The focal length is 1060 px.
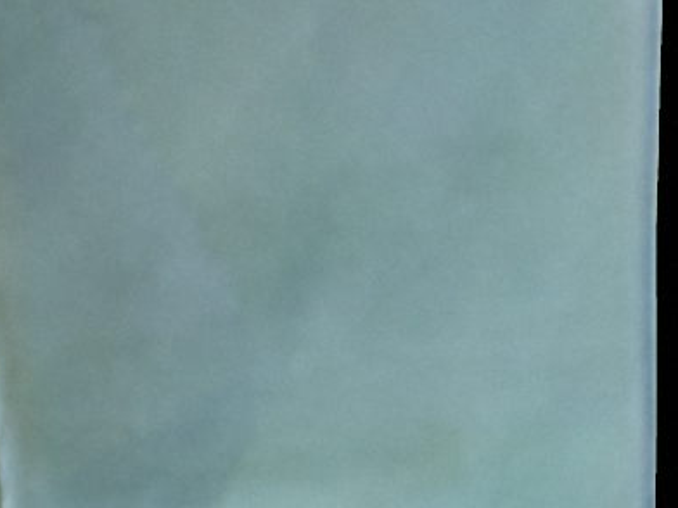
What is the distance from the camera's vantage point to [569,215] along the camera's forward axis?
9.4 centimetres

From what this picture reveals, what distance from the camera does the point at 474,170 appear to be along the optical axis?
92 millimetres

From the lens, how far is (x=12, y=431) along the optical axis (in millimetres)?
95

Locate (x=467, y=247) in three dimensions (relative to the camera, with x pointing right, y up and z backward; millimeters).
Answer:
(11, 1, -94)

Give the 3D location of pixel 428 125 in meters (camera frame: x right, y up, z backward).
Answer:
(0.008, 0.011, -0.090)

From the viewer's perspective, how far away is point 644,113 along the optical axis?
0.091m

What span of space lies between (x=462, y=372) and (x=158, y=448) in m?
0.029

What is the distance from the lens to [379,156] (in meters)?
0.091

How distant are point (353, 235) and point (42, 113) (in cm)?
2.8

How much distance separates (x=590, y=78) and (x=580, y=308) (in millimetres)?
21

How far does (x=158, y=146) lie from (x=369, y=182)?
18 mm

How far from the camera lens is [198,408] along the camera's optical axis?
9.6cm

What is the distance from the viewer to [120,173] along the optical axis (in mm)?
90

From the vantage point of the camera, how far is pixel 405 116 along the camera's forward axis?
0.090 metres

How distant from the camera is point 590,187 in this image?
0.306 feet

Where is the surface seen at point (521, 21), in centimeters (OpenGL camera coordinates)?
(1.5, 1.9, -8.8)

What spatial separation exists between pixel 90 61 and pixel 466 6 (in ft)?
0.102

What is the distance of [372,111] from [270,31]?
0.011 m
